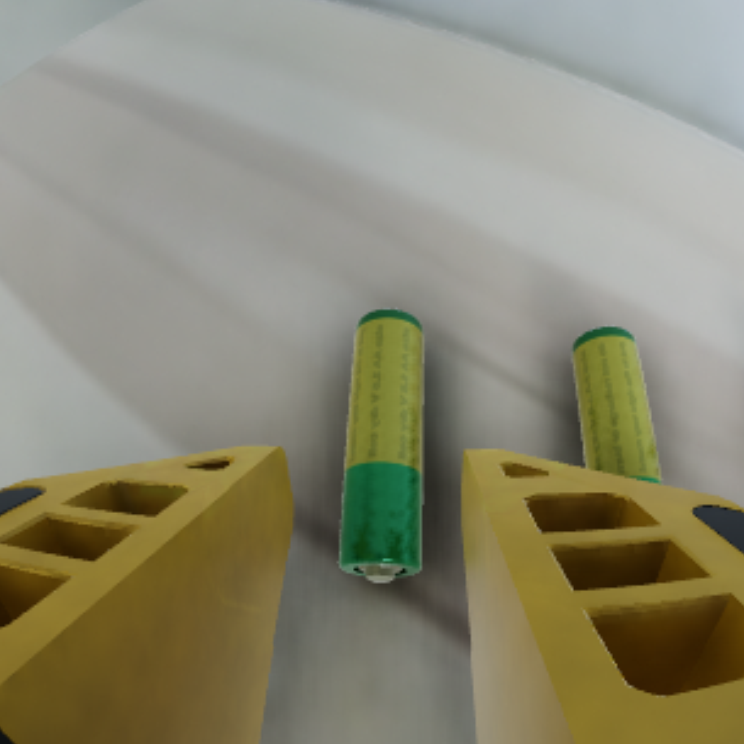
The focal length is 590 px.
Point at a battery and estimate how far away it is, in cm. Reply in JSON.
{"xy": [391, 547], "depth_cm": 8.7}
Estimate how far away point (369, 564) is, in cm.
8.7
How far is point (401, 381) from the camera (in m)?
0.104
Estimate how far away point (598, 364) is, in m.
0.108
